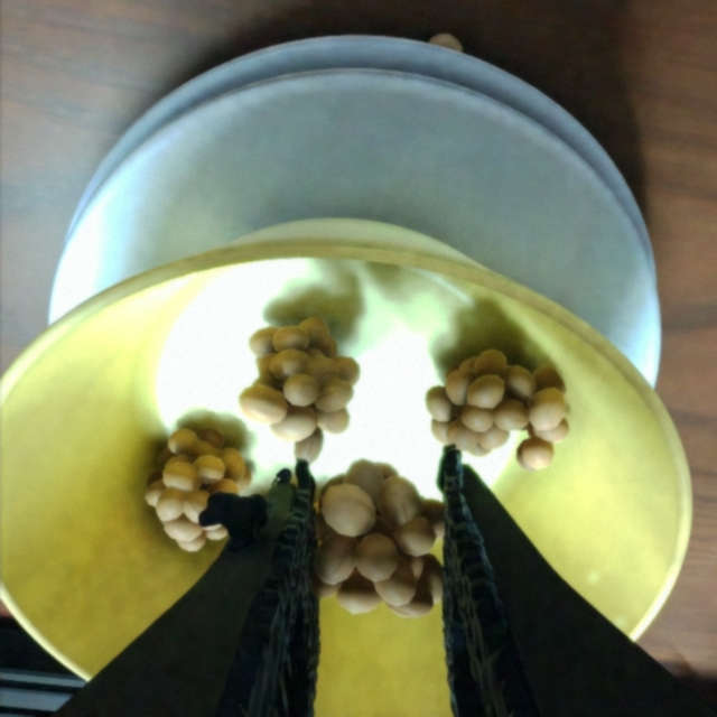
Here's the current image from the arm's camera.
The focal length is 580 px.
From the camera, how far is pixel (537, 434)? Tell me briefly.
Looks like 12 cm.
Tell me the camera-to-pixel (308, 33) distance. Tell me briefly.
The depth is 13 cm.
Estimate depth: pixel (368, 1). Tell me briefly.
About 13 cm.
